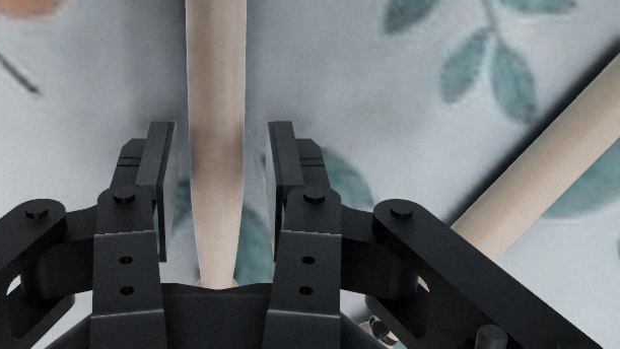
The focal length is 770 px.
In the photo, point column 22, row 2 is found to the left of the gripper.
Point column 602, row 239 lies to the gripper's right.
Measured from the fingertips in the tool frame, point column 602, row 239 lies 0.120 m right, 0.038 m down and 0.017 m forward.
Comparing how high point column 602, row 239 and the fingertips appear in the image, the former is lower.
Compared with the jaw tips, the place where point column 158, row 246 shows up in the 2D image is lower.
